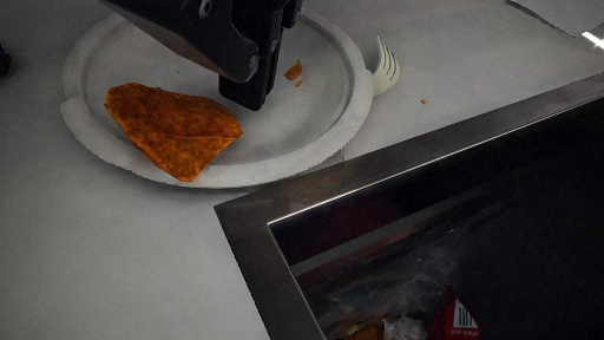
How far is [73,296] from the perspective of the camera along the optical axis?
0.133 metres

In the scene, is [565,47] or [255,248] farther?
[565,47]

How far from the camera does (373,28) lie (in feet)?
0.847

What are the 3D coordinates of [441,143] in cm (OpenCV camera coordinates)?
(6.9, -1.3, 19.5)

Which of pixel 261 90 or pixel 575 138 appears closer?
pixel 261 90

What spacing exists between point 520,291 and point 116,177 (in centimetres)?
53.6

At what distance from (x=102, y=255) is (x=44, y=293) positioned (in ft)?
0.067

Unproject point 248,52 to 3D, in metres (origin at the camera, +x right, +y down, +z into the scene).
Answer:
(-0.017, -0.037, 0.126)

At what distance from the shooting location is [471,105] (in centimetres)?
21.8

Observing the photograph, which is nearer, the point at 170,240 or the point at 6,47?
the point at 170,240

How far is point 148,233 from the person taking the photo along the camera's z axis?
0.151 meters

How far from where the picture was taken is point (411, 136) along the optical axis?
198mm

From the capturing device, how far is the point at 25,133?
0.175 metres

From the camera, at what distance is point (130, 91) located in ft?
0.491

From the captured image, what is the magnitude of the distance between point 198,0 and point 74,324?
109mm

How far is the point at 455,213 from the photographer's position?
1.700 feet

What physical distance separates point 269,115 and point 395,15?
13.6 cm

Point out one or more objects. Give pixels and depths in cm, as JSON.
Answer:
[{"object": "beige fork", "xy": [387, 65], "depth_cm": 22.0}, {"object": "orange corn chip", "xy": [191, 136], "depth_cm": 16.0}]
